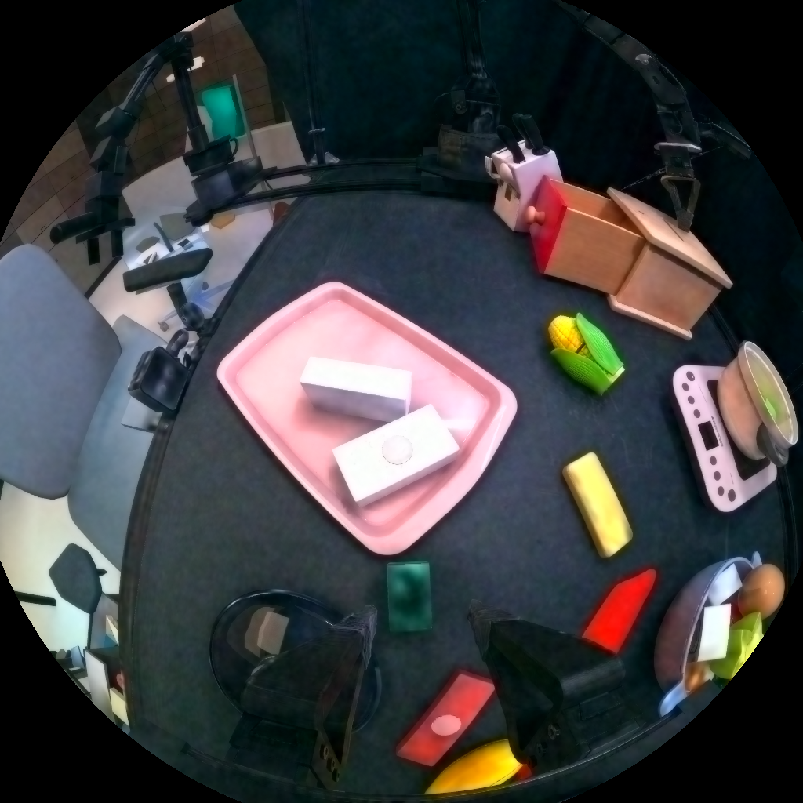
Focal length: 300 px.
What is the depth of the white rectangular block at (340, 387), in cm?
19.6
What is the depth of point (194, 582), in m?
0.150
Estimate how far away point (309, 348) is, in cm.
24.6
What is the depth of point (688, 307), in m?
0.233
